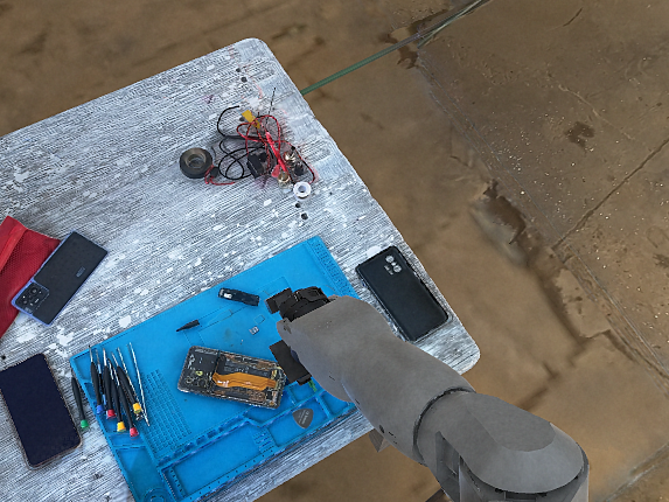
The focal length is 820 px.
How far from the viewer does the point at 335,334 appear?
3.227 feet

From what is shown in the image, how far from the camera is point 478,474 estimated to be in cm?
72.9

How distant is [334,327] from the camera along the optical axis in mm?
996

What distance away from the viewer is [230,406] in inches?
52.01

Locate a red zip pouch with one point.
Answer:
[9, 258]

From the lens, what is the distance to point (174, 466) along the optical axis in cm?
127.6

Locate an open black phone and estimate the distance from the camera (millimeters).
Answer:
(250, 382), 1330 millimeters

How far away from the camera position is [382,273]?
4.732 ft

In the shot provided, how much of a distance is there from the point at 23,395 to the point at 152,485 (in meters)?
0.25

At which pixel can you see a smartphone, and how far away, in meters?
(41, 415), 1.298 meters

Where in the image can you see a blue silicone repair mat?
[165,466]

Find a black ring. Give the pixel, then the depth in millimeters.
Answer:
[186, 169], 1501 millimeters

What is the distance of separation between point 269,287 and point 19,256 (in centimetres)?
42.5

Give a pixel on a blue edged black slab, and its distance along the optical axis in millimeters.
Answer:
[39, 300], 1386 millimeters

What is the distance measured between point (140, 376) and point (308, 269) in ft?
1.09

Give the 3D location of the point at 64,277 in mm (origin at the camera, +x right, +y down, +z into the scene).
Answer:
(-456, 44, 1409)

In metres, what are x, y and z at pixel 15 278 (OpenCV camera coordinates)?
(-0.536, 0.046, 1.403)

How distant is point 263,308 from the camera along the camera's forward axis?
1.40m

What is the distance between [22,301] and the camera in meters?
1.38

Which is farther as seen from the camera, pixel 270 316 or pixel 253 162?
pixel 253 162

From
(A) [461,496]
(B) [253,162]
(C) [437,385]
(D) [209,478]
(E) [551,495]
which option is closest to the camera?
(E) [551,495]

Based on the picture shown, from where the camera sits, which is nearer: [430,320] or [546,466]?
[546,466]

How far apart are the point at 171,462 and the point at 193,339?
20.5 centimetres
